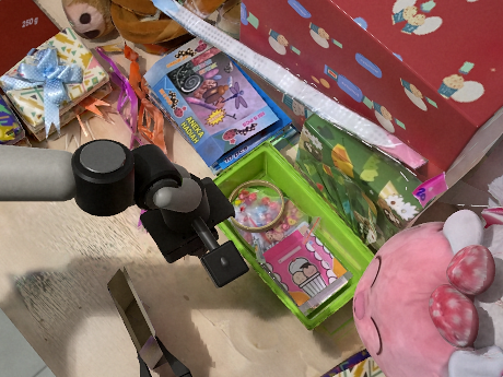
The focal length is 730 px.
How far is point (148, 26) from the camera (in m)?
1.187
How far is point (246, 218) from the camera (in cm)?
113.5
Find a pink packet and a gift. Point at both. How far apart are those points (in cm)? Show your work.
Pink packet: at (318, 242), depth ≈ 110.7 cm
Gift: at (27, 84), depth ≈ 115.8 cm
Gap in the image plane ≈ 51.6 cm
Depth gap = 115.8 - 110.7 = 5.1 cm
Distance = sqrt(gap in the image plane^2 + depth gap^2) = sqrt(51.6^2 + 5.1^2) = 51.9 cm
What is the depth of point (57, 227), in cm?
117.6
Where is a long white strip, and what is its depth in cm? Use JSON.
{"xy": [414, 164], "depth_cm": 92.6}
